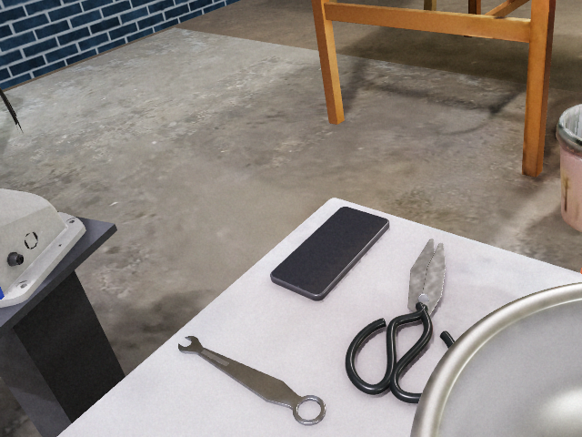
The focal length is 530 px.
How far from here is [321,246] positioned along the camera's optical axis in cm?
66.1

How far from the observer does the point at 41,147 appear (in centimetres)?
221.8

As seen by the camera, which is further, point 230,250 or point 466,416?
point 230,250

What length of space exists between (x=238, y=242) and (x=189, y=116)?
978mm

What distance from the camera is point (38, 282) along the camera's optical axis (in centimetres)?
65.9

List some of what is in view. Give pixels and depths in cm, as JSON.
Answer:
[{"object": "black phone", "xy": [314, 279], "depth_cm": 61.2}, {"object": "metal wrench", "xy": [276, 388], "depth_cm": 50.5}, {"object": "black-handled scissors", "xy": [430, 260], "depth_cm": 61.3}]

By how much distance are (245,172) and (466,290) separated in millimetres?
1309

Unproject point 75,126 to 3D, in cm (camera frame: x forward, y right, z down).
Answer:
(236.2, -95.8, -41.1)

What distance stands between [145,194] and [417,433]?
158.1cm

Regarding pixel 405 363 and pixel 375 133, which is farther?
pixel 375 133

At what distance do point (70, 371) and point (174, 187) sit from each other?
108.6 cm

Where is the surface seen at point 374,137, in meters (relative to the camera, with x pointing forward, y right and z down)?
(1.902, 0.299, -0.289)

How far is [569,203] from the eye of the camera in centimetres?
133.0

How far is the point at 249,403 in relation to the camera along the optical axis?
500 mm

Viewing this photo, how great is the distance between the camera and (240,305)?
0.61 m

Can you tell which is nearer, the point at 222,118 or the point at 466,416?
the point at 466,416

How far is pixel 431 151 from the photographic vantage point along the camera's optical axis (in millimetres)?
1771

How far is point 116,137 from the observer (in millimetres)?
2199
